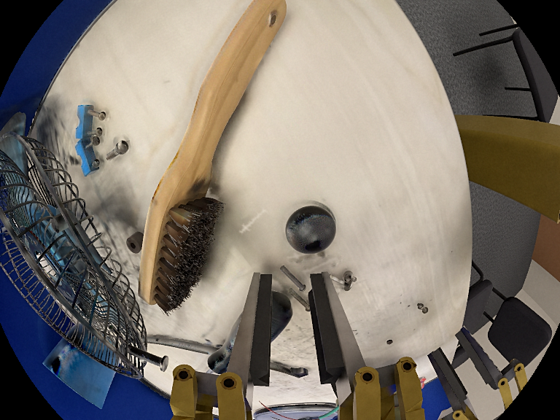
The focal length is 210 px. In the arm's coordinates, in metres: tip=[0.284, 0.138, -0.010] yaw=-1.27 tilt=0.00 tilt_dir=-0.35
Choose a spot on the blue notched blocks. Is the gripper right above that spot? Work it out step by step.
Blue notched blocks: pixel (86, 110)
Spot straight below the gripper: (290, 274)
Offset right in the image: about -0.150 m
Offset up in the image: about 0.130 m
Image right, in the arm's axes = (cos(yaw), sin(yaw)) = (cos(-1.27), sin(-1.27)) = (0.296, -0.955)
Image up, in the arm's axes = (-sin(yaw), cos(yaw)) = (0.955, 0.296)
Move = offset right * image right + offset up * image up = -0.150 * (0.296, -0.955) + 0.130 * (0.955, 0.296) = (0.080, 0.182) m
New position = tip + move = (0.284, 0.138) + (0.080, 0.182) = (0.364, 0.320) m
Distance to move = sqrt(0.080^2 + 0.182^2) = 0.199 m
Lined up (within 0.02 m)? 0.199 >= 0.02, so no
